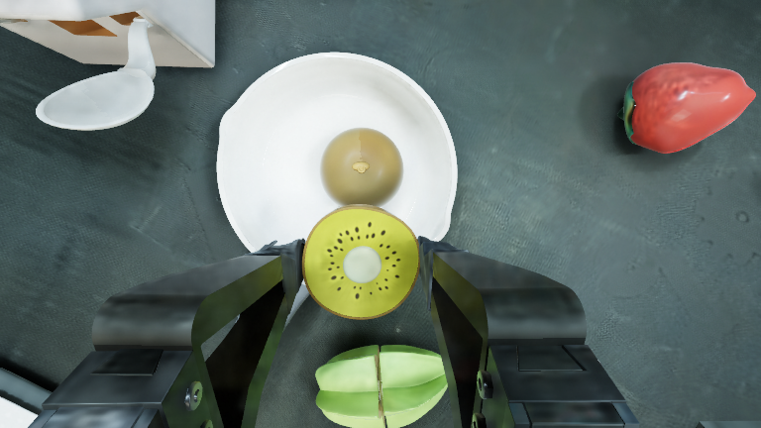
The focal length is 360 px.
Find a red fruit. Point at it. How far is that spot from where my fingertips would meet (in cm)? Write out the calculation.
Where the fingertips would meet: pixel (363, 244), depth ≈ 15.1 cm
Red fruit: pixel (706, 100), depth ≈ 16.7 cm
Forward = object depth - fingertip depth = 16.7 - 15.1 = 1.6 cm
Right of the fingertips ≈ 15.8 cm
Down from the fingertips ≈ -6.5 cm
Distance = √(forward² + right² + down²) = √(1.6² + 15.8² + (-6.5)²) = 17.2 cm
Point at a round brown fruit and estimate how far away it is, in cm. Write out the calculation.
Location: (368, 156)
Opposite edges: (320, 166), (404, 168)
Size in the image = √((404 - 320)² + (168 - 166)²) = 84 px
Physical size ≈ 4.3 cm
Depth = focal length × physical size / size in the image = 360 × 4.3 / 84 = 18.4 cm
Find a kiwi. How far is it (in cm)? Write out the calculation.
Location: (365, 266)
Opposite edges: (302, 262), (419, 262)
Size in the image = 419 - 302 = 117 px
Physical size ≈ 4.5 cm
Depth = focal length × physical size / size in the image = 360 × 4.5 / 117 = 13.8 cm
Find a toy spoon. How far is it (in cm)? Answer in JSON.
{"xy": [95, 100], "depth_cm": 12.9}
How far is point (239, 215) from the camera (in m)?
0.184
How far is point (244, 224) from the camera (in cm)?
18.5
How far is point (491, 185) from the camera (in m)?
0.213
